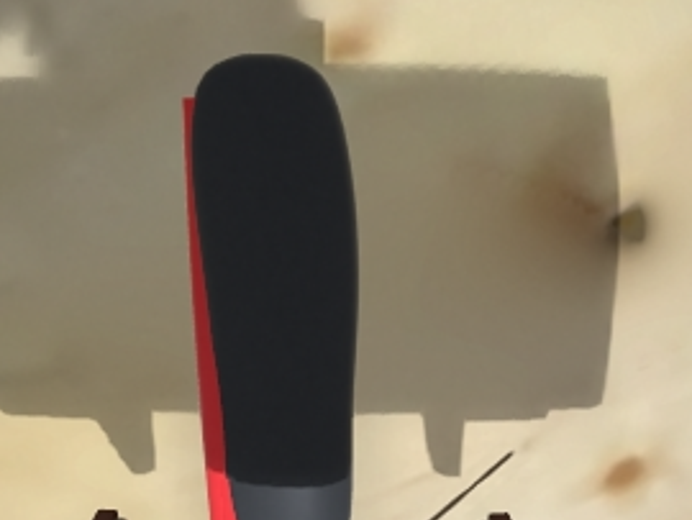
Q: How far back from the lens is the spot at pixel [149, 113] (cm)?
A: 14.6 cm
Q: Could you estimate how far the spot at pixel [37, 270] is from the camera (cm)?
A: 15.3 cm
Q: Compute the depth of the spot at pixel [29, 34] in camera coordinates. Answer in cm.
A: 14.2 cm
Q: What margin of depth does the spot at pixel [634, 508] have over the spot at pixel [275, 162] (cm)?
A: 4.1 cm
Q: So how far away from us is the spot at pixel [170, 388] in this picture (cm)?
A: 15.9 cm
